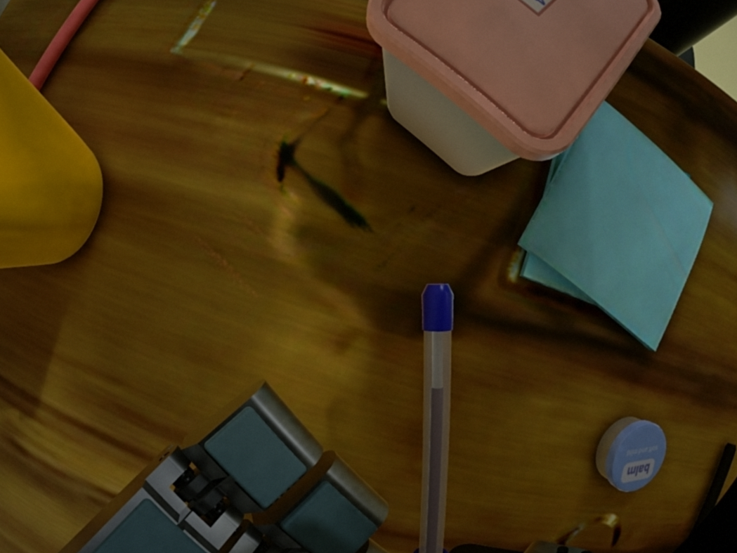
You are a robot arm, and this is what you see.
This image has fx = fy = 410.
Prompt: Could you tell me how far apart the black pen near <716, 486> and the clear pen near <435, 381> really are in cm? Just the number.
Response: 24.2

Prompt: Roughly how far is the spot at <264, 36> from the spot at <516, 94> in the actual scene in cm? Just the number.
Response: 13.6

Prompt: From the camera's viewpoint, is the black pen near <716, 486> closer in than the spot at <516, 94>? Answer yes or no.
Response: no

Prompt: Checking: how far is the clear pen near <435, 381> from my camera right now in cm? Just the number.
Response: 11.2

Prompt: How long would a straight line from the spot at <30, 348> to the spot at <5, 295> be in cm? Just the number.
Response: 3.5

